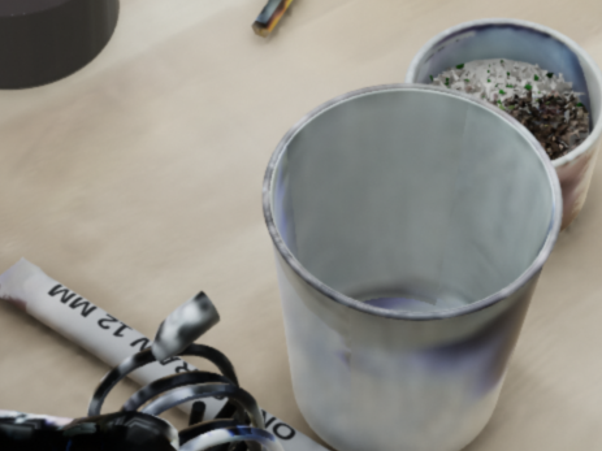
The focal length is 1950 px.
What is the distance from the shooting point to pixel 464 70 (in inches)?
30.94

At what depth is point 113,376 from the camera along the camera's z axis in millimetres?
647

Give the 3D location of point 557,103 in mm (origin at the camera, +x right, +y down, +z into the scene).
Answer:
(102, -49, 772)

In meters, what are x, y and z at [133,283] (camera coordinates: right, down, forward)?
(-0.066, 0.023, 0.768)

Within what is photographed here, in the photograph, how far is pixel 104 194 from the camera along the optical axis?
2.608 ft

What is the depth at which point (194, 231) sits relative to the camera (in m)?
0.784

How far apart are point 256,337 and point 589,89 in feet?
0.540

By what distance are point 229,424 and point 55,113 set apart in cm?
21.3

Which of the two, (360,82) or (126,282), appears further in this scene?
(360,82)

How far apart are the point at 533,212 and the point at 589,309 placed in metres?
0.100

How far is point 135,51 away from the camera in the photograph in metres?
0.843

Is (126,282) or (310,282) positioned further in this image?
(126,282)

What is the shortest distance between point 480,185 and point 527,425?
97 millimetres

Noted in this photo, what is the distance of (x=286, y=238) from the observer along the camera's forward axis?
2.263 ft

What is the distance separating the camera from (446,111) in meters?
0.684

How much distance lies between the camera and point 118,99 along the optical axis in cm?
82.6

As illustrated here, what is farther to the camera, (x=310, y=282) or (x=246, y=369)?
(x=246, y=369)

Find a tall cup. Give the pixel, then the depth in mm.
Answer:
(372,312), 621 mm
